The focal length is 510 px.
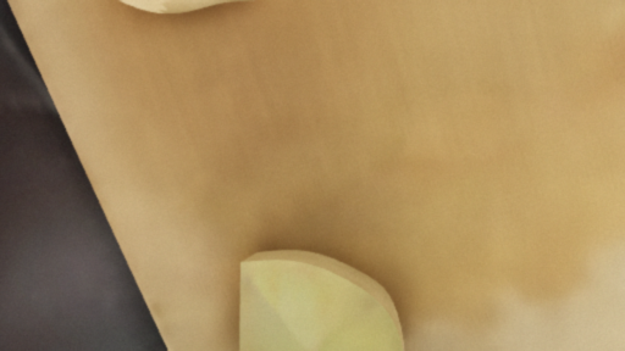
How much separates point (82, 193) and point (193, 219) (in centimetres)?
3.0

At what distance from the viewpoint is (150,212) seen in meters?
0.11

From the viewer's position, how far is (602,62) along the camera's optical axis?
0.347ft

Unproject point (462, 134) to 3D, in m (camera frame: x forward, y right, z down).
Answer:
(0.109, 0.032, -0.009)

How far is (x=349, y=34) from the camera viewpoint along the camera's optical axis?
10.3 centimetres

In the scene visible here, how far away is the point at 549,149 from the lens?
110 millimetres

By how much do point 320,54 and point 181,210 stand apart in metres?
0.04

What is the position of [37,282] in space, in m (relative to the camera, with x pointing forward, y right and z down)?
(0.125, -0.067, 0.026)

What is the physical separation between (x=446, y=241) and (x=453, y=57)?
1.58 inches

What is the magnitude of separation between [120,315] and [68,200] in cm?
3.1

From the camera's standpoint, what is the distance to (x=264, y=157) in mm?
109

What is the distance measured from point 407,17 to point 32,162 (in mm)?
90

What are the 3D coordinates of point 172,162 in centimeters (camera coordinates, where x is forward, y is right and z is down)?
(10.8, -3.0, -0.3)

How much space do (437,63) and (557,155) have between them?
0.03m

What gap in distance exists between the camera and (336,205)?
0.11 meters

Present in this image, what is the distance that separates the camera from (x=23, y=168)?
0.12 meters

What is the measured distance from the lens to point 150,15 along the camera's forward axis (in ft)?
0.33

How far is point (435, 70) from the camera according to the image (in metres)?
0.10
